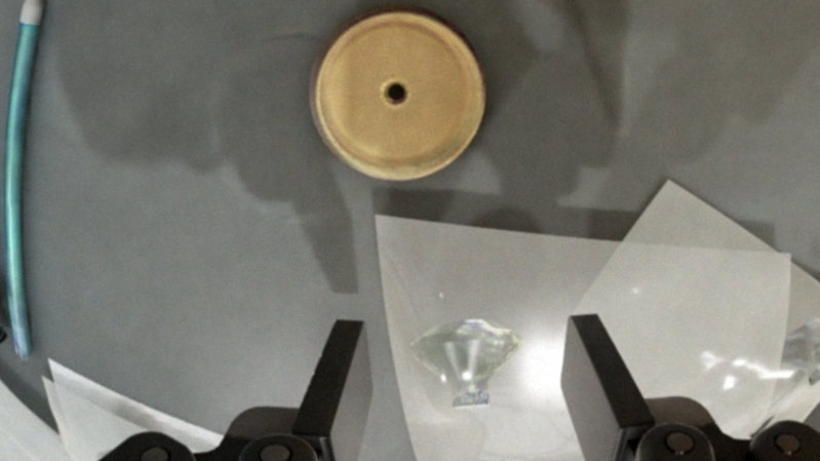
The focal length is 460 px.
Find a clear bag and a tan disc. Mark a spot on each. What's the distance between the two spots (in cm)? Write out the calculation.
Clear bag: at (811, 329), depth ≈ 10.8 cm
Tan disc: at (397, 129), depth ≈ 10.6 cm
Offset across the image ≈ 14.0 cm
Depth offset = 10.8 - 10.6 = 0.2 cm
Distance = √(offset across the image² + depth offset²) = √(14.0² + 0.2²) = 14.0 cm
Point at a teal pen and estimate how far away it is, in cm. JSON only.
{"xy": [14, 140], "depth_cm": 10.4}
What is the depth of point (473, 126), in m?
0.11
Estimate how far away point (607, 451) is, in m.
0.07
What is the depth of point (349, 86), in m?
0.10
